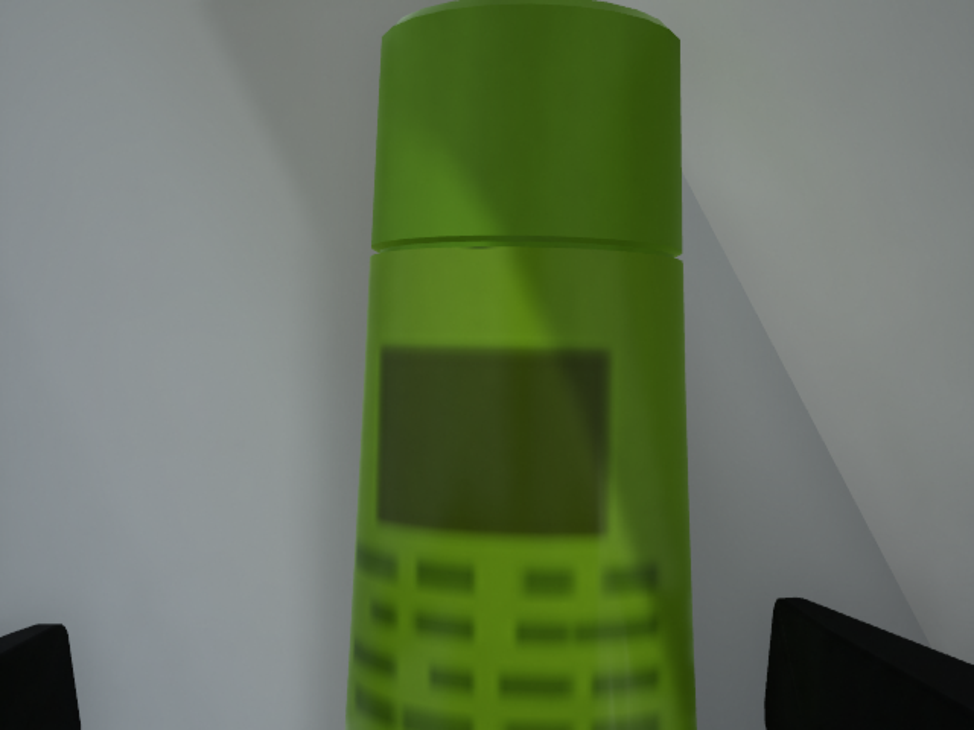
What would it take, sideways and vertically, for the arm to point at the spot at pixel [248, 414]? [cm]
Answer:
left: 1.8 / up: 2.2
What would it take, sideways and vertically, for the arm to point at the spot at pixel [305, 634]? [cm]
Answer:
left: 1.2 / up: 0.0
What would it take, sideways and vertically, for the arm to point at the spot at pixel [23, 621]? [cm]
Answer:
left: 4.2 / up: 0.2
